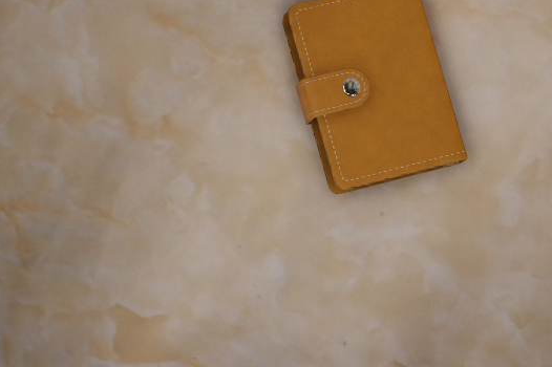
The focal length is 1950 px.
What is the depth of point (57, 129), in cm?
101.7
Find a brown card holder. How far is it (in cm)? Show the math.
Pixel: (399, 83)
Opposite edges: (300, 105), (440, 65)
Span in pixels = √((440 − 300)² + (105 − 65)²) = 146 px
Real span ≈ 8.0 cm
Distance = focal length × real span / span in pixels = 1950 × 8.0 / 146 = 106.8 cm
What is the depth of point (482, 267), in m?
1.050
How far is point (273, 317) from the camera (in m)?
1.021
